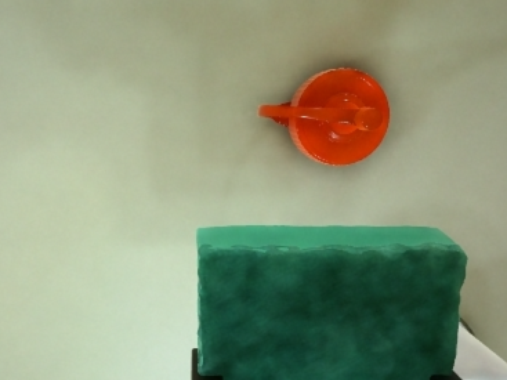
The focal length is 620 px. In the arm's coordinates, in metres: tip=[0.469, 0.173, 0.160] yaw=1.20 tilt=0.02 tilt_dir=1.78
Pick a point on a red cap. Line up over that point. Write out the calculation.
Red cap: at (352, 100)
Spot straight below the gripper: (246, 259)
Gap right in the picture ≈ 0.042 m
Gap up in the picture ≈ 0.075 m
Picture right, in the arm's axes = (cos(yaw), sin(yaw)) = (cos(1.20), sin(1.20)) = (0.362, 0.932)
Picture up, in the arm's axes = (-sin(yaw), cos(yaw)) = (-0.932, 0.362)
Move = gap right × picture right + gap up × picture up = 0.042 × (0.362, 0.932) + 0.075 × (-0.932, 0.362) = (-0.055, 0.066) m
New position = tip + move = (0.469, 0.173) + (-0.055, 0.066) = (0.414, 0.239) m
Length of the move = √((-0.055)² + 0.066²) = 0.086 m
Lined up to begin with (within 0.02 m)? 0.086 ≥ 0.02, so no
